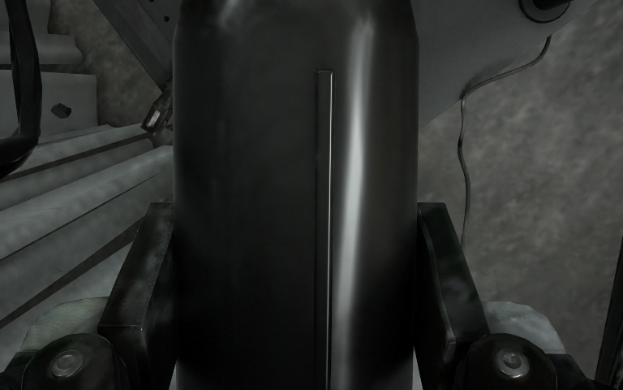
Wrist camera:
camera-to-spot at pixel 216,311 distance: 10.1 centimeters
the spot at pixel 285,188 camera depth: 9.6 centimeters
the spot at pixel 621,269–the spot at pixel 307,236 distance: 23.5 centimeters
